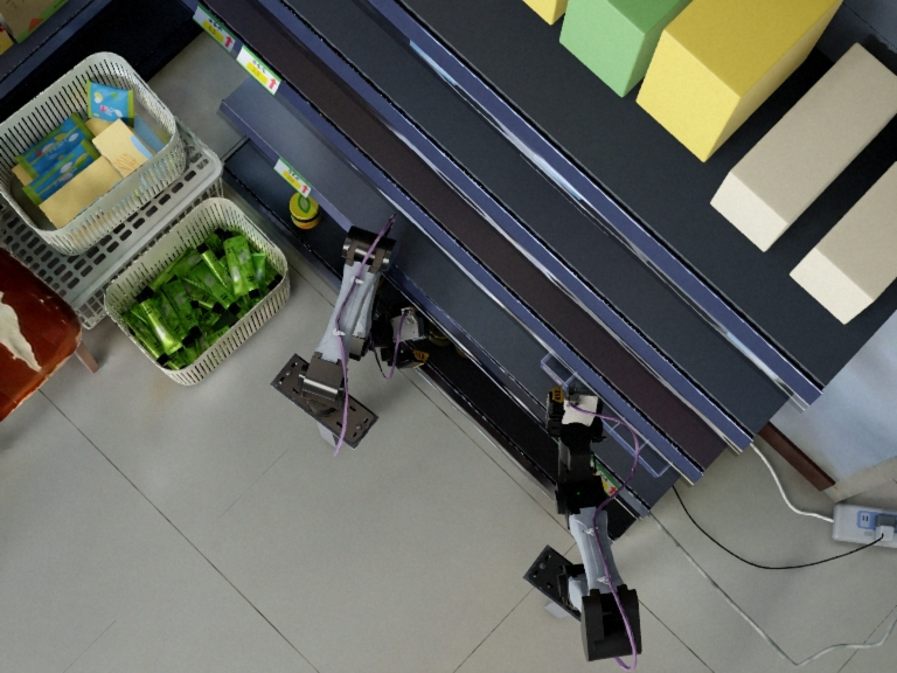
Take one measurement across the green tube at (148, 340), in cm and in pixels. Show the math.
Real span ≈ 15.3 cm
Opposite edges: (125, 310), (166, 363)
Apparent span = √((166 - 125)² + (363 - 310)²) = 67 px
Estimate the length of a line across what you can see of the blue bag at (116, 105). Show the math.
Real span ≈ 9.6 cm
Opposite edges: (87, 98), (132, 109)
Apparent span = √((132 - 87)² + (109 - 98)²) = 46 px
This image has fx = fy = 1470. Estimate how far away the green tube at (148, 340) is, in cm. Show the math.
Depth = focal length × real span / apparent span = 1470 × 15.3 / 67 = 335.7 cm
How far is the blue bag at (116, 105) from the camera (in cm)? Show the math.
Depth = focal length × real span / apparent span = 1470 × 9.6 / 46 = 306.8 cm
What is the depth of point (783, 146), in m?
1.600
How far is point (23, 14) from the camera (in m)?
2.966
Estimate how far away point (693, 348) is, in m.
2.020
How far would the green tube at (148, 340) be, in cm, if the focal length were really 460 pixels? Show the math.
Depth = focal length × real span / apparent span = 460 × 15.3 / 67 = 105.0 cm
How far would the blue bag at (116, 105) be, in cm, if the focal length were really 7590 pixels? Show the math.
Depth = focal length × real span / apparent span = 7590 × 9.6 / 46 = 1584.0 cm
